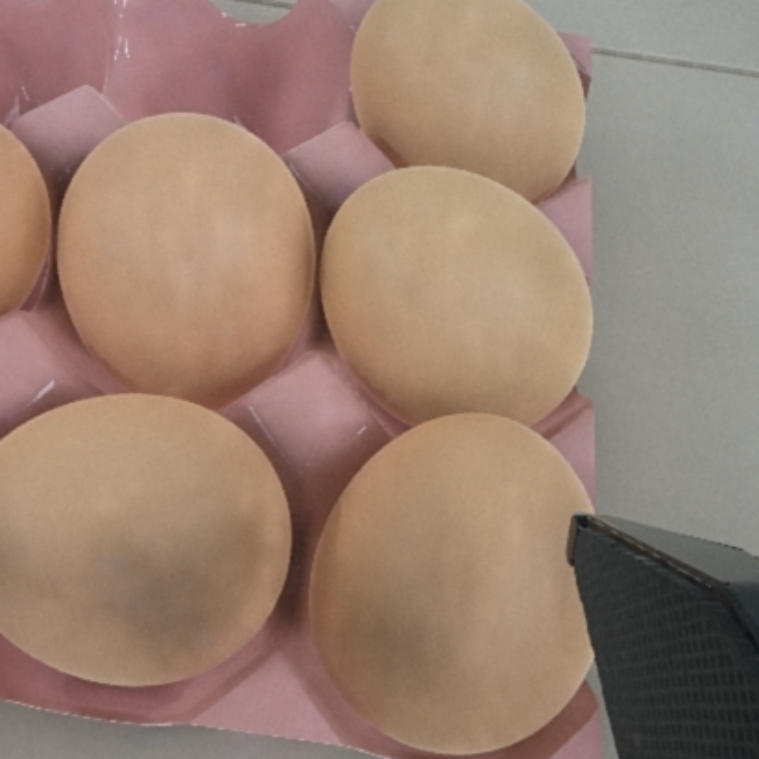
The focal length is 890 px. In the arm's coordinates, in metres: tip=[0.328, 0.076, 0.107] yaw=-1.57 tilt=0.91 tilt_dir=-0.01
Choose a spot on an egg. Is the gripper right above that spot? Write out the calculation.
Egg: at (473, 652)
Where the gripper would land: (282, 622)
Error right in the picture ≈ 0.024 m
Error up in the picture ≈ -0.008 m
Picture right, in the arm's axes = (cos(yaw), sin(yaw)) = (cos(-1.57), sin(-1.57)) = (0.001, -1.000)
Picture up, in the arm's axes = (-sin(yaw), cos(yaw)) = (1.000, 0.001)
Move = error right * picture right + error up * picture up = 0.024 * (0.001, -1.000) + (-0.008) * (1.000, 0.001) = (-0.008, -0.024) m
New position = tip + move = (0.328, 0.076) + (-0.008, -0.024) = (0.320, 0.052) m
Length of the move = sqrt((-0.008)^2 + (-0.024)^2) = 0.025 m
Lined up (within 0.02 m)? 0.025 >= 0.02, so no
